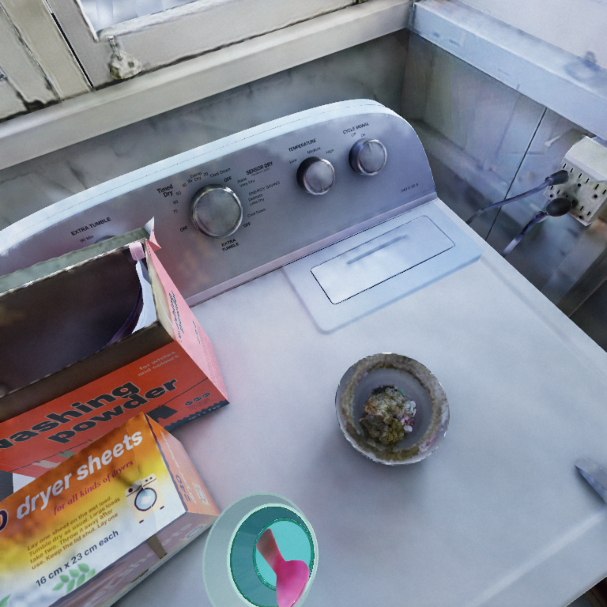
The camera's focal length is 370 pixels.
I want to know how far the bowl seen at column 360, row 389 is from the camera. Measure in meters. About 0.465 m from the camera.
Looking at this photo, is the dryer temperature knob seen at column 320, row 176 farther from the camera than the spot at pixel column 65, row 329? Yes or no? Yes
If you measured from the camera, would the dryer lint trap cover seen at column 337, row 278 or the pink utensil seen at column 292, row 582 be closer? That's the pink utensil.
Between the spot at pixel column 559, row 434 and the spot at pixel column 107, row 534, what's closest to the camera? the spot at pixel column 107, row 534
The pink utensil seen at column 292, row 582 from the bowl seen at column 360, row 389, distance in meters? I'd say 0.220 m.
